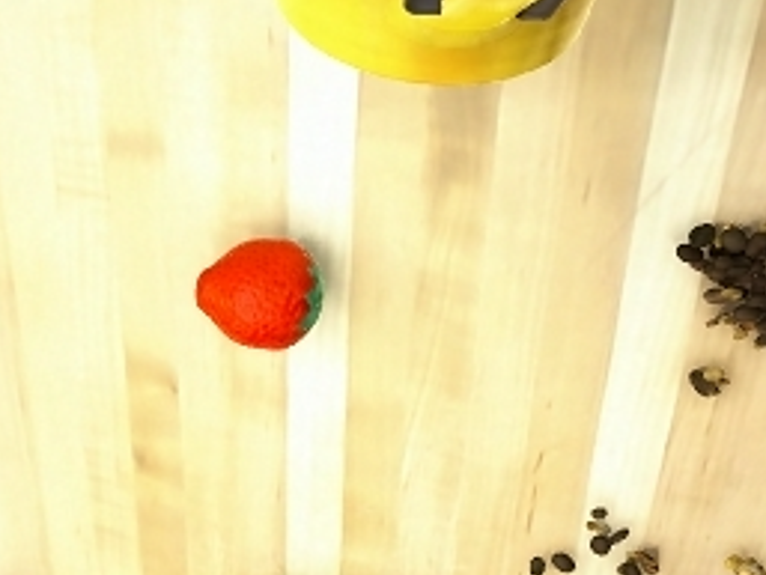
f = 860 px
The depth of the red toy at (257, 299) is 31.8 centimetres.
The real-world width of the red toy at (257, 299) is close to 4.5 centimetres.
